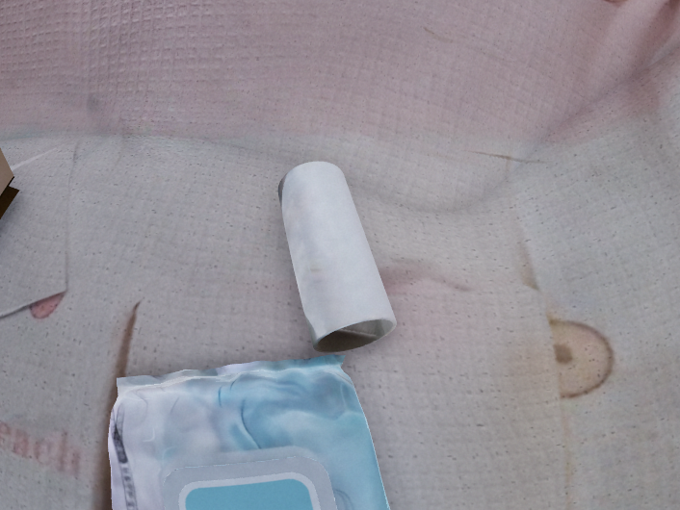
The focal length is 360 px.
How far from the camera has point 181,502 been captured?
99mm

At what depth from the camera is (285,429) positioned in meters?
0.121

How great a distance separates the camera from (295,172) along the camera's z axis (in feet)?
0.652

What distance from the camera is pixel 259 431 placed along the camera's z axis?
11.9 cm

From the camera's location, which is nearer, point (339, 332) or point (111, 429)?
point (111, 429)

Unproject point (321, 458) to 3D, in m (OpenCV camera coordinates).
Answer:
(-0.009, 0.076, 0.120)

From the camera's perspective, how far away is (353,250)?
0.172 m

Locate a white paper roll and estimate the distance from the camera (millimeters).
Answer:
[327,300], 159 millimeters

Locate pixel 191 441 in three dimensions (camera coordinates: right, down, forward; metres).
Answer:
(-0.056, 0.067, 0.112)

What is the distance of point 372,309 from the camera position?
0.156 meters

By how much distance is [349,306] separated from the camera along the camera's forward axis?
6.10 inches

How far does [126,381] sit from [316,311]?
96 millimetres

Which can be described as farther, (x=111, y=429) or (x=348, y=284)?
(x=348, y=284)

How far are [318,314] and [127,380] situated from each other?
0.315 feet

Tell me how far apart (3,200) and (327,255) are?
0.822 feet

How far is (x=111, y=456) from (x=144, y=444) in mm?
16

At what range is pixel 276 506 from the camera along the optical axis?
0.342 ft
